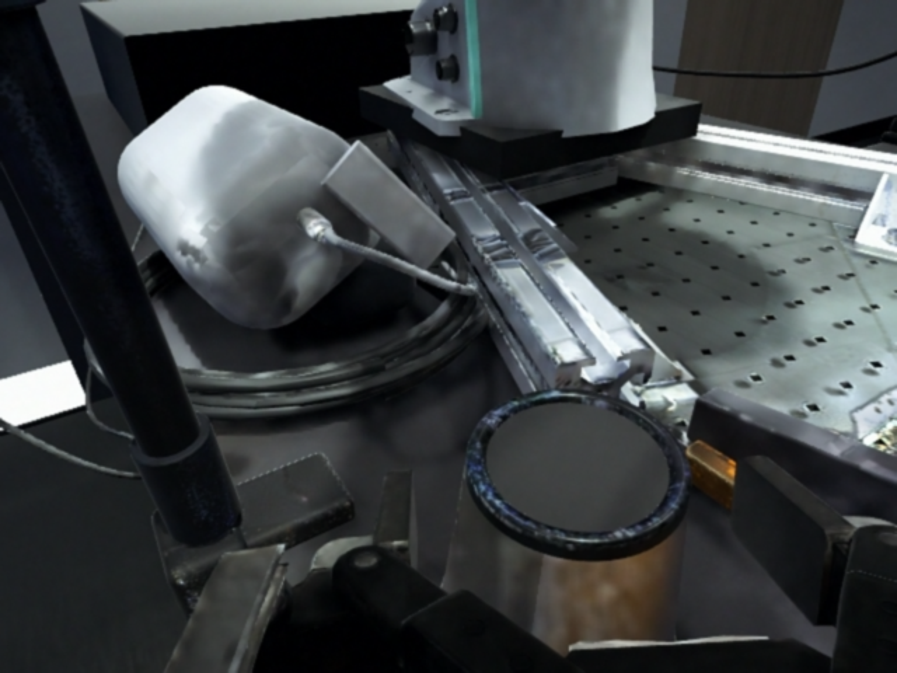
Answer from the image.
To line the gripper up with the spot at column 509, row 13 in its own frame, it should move 0.01 m right and 0.17 m up.
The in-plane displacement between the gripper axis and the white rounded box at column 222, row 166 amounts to 0.13 m left and 0.08 m up.
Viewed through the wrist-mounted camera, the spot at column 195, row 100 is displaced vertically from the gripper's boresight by 0.12 m up.
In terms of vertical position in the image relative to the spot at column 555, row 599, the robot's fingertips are further up.
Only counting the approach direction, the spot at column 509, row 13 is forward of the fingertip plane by 0.24 m.
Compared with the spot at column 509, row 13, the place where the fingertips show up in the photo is lower.
